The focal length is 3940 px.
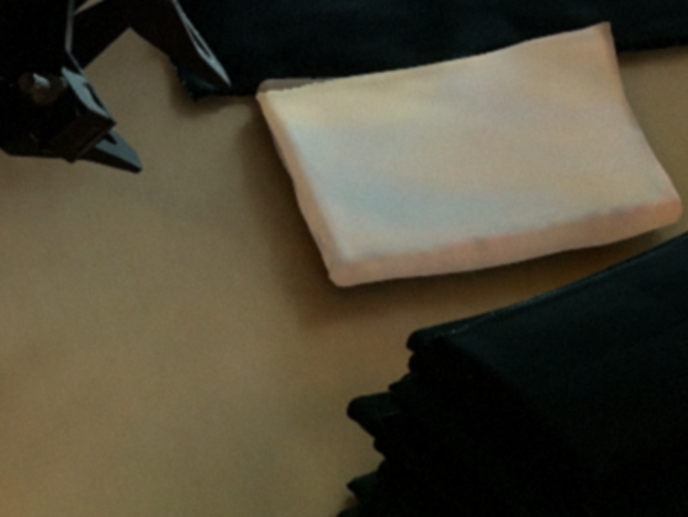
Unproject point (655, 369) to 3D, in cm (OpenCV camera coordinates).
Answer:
(11.5, 4.1, 146.0)

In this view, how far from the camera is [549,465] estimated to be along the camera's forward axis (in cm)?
143.5

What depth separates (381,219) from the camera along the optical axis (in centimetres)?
169.4

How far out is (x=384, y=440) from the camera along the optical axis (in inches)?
60.42

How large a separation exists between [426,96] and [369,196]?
0.08m

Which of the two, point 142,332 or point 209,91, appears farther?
point 209,91

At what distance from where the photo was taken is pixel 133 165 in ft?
5.43

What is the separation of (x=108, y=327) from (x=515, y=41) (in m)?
0.28

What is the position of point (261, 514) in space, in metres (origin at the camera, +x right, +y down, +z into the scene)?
(-0.033, 0.101, 1.554)

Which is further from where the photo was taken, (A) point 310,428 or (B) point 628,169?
(B) point 628,169

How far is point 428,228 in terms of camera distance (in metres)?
1.69

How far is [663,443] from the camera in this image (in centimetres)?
142.2

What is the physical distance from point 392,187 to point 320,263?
50mm

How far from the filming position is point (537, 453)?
1440 millimetres

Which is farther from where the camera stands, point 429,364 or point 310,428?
point 310,428

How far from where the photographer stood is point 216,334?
165.0 cm

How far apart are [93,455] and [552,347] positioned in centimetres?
21.0
